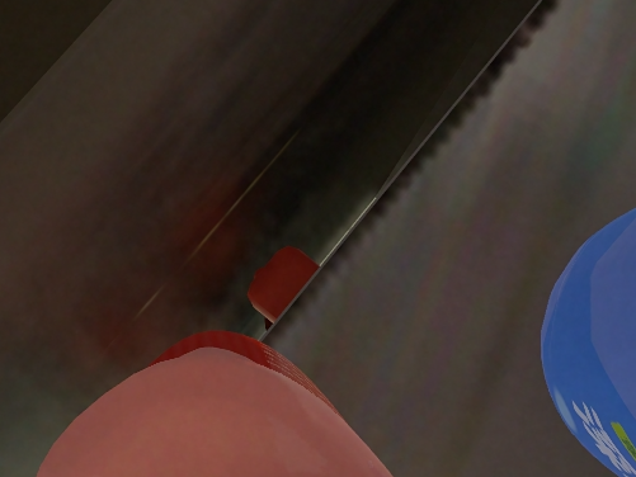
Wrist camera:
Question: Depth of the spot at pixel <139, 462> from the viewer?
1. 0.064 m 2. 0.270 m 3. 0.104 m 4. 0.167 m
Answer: 3

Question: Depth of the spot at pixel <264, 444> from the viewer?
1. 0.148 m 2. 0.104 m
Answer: 2

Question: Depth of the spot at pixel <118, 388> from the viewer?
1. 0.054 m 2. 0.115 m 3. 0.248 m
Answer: 2

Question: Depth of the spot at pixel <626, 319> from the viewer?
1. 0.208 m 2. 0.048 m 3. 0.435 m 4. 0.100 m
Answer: 1

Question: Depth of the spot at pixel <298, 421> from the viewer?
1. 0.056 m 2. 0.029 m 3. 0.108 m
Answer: 3

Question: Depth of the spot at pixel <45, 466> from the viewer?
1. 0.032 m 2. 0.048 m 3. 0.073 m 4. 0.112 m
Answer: 4

